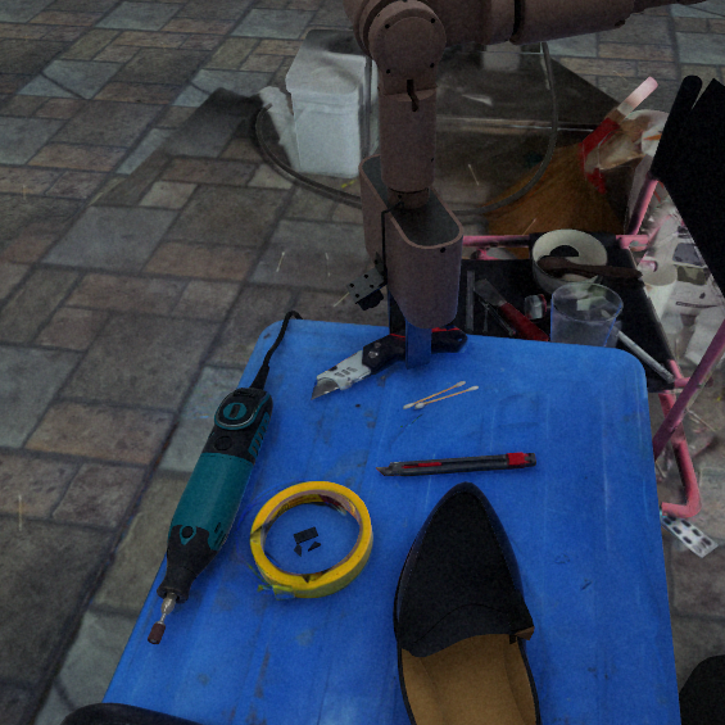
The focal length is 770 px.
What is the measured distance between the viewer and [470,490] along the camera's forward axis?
2.088 feet

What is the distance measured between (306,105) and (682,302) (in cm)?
98.9

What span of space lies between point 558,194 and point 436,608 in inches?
56.24

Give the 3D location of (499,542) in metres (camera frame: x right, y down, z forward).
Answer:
(0.106, 0.138, 0.602)

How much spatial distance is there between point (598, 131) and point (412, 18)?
55.30 inches

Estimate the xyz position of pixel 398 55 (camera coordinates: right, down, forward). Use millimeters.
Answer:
(27, -229, 564)

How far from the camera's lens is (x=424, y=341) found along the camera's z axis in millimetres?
771

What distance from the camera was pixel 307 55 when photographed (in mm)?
1898

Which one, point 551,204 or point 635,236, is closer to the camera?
point 635,236

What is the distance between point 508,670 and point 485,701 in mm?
30

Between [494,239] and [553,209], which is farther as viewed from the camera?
[553,209]

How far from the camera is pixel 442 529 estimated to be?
61.2 centimetres

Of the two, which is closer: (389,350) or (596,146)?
(389,350)

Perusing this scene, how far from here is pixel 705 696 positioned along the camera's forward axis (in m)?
1.029

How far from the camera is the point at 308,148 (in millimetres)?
1948

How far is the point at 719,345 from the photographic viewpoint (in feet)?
2.909

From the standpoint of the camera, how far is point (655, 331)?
43.01 inches
